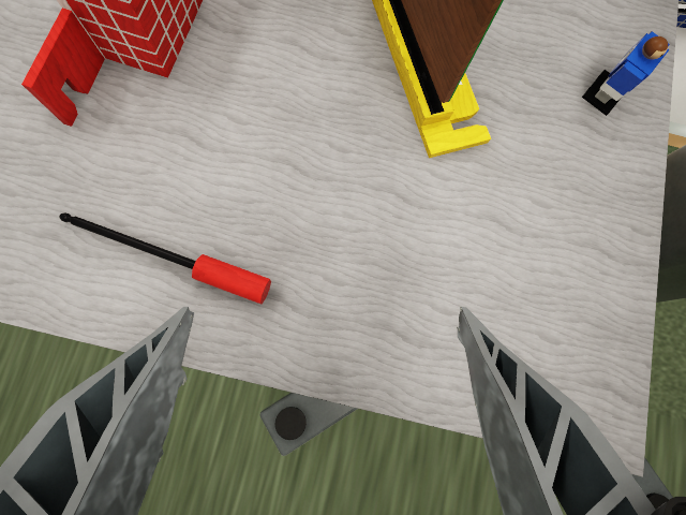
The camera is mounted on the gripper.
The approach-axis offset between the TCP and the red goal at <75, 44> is 7 in.
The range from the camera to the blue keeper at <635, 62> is 10 in.
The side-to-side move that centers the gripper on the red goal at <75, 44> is 6 in to the left.
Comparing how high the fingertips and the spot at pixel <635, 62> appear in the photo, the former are lower.
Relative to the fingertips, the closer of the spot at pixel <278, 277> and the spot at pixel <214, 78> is the spot at pixel <278, 277>.
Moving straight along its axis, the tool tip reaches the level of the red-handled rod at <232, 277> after 3 in.
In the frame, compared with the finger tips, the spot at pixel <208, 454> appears lower.
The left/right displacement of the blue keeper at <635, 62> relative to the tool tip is 7 in to the right.
